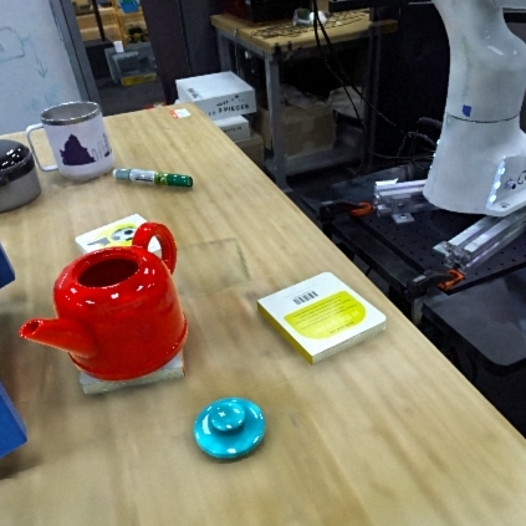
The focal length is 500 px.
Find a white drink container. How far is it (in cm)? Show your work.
Pixel: (81, 154)
Edges: (58, 104), (79, 178)
Size in the image = sqrt((79 - 58)^2 + (178 - 104)^2) = 77 px
True size: about 12.4 cm
Depth = focal length * true size / size in the image = 500 * 12.4 / 77 = 80.5 cm
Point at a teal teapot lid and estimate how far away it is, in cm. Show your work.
Pixel: (219, 425)
Edges: (193, 427), (264, 427)
Size in the image = 264 - 193 = 71 px
True size: about 5.6 cm
Depth = focal length * true size / size in the image = 500 * 5.6 / 71 = 39.4 cm
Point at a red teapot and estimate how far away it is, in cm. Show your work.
Pixel: (110, 294)
Edges: (80, 256), (144, 376)
Size in the image = sqrt((144 - 80)^2 + (376 - 256)^2) = 136 px
True size: about 11.7 cm
Depth = focal length * true size / size in the image = 500 * 11.7 / 136 = 43.0 cm
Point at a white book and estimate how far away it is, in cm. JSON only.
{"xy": [311, 317], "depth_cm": 48.5}
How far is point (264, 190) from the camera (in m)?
0.731
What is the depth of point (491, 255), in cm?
82.5
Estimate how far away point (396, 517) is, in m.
0.340
